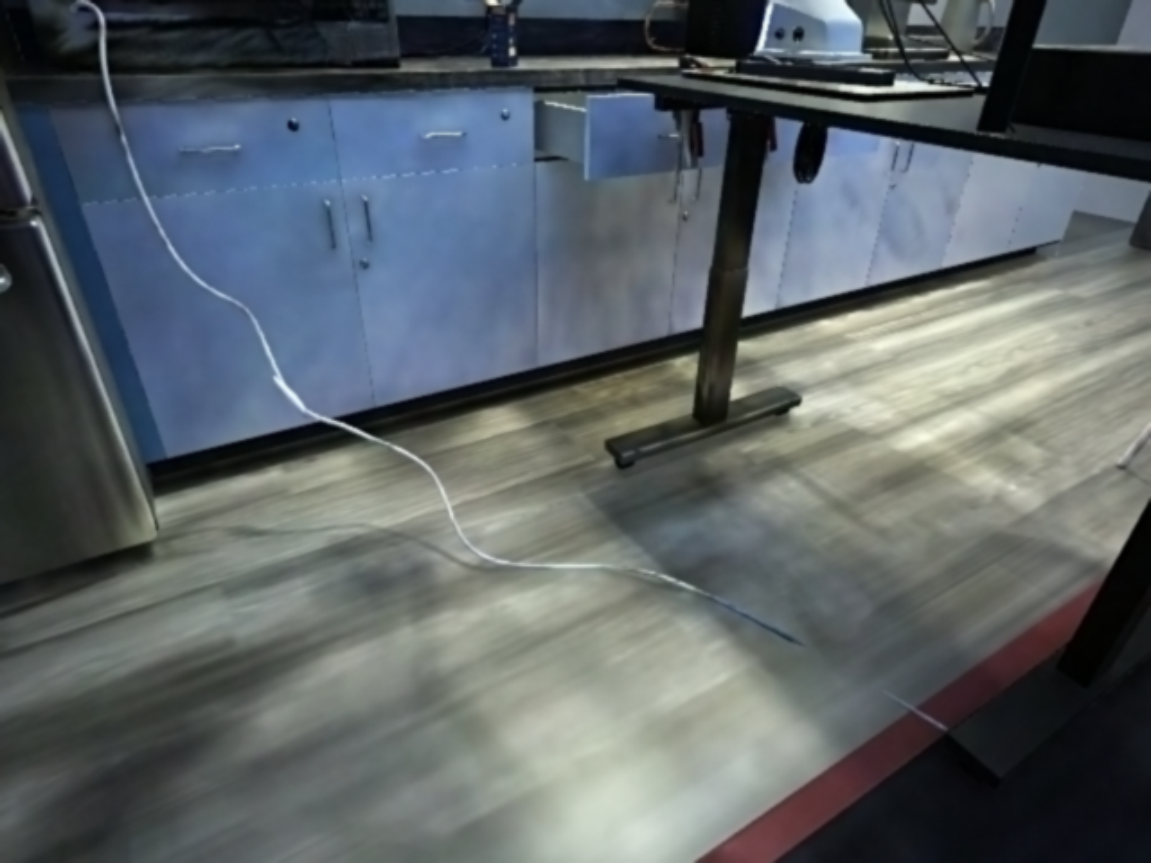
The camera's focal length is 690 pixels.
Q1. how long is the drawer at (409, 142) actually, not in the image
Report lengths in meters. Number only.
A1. 0.48

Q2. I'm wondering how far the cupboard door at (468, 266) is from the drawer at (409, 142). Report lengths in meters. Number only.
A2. 0.33

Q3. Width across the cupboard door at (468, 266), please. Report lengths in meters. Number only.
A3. 0.48

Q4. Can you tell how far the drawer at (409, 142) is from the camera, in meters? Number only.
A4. 1.55

